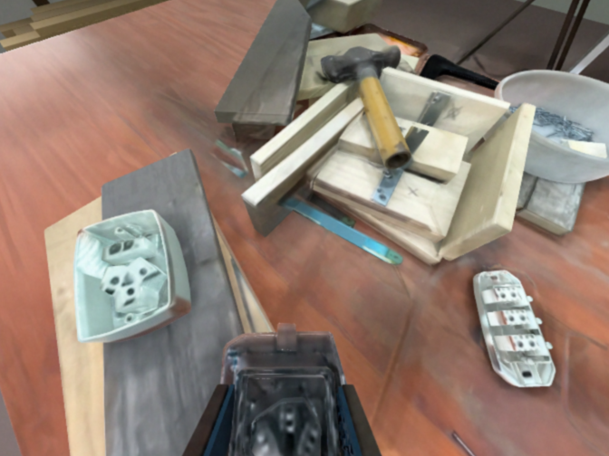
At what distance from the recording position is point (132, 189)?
20.7 centimetres

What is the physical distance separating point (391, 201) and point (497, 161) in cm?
10.7

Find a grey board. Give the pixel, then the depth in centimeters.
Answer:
[275,80], 28.7 centimeters

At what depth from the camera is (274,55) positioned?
1.037 feet

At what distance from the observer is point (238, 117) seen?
25.9 cm

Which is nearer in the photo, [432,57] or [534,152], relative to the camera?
[534,152]

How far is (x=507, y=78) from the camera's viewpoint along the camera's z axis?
319 mm

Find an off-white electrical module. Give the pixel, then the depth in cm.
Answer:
(506, 299), 21.2 cm

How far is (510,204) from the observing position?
18.6 cm

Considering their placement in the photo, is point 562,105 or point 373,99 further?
point 562,105

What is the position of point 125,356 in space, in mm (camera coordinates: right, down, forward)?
(-124, 89, 144)

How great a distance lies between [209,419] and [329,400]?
58mm

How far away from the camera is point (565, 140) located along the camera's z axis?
334mm

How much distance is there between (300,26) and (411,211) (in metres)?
0.371

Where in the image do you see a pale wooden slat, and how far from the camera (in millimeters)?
(306, 158), 231 millimeters

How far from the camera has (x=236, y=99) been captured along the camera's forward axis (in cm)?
26.4

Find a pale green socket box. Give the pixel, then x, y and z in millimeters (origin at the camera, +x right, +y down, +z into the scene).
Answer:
(121, 288), at (-122, 40, 137)

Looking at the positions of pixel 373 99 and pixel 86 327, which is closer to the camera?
pixel 86 327

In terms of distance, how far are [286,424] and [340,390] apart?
28mm

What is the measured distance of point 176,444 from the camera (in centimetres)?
12.6

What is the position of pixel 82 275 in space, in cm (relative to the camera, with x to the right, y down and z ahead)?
(-15.2, 3.2, 13.9)
